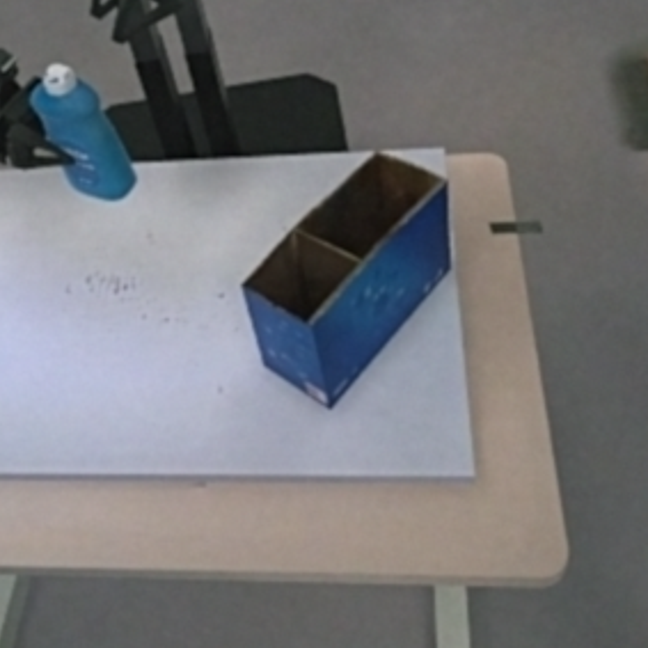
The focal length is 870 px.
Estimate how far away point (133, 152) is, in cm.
197.2
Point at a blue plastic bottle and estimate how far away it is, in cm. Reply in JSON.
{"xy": [108, 168], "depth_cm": 102.4}
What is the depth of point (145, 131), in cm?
201.5
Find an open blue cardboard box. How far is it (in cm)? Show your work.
Pixel: (356, 294)
Endpoints: (267, 368), (434, 173)
Span in pixels = sqrt((434 - 267)^2 + (368 - 173)^2) = 257 px
Physical span: about 29.7 cm
Distance = focal length * physical span / span in pixels = 870 * 29.7 / 257 = 100.5 cm
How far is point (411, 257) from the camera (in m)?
0.99
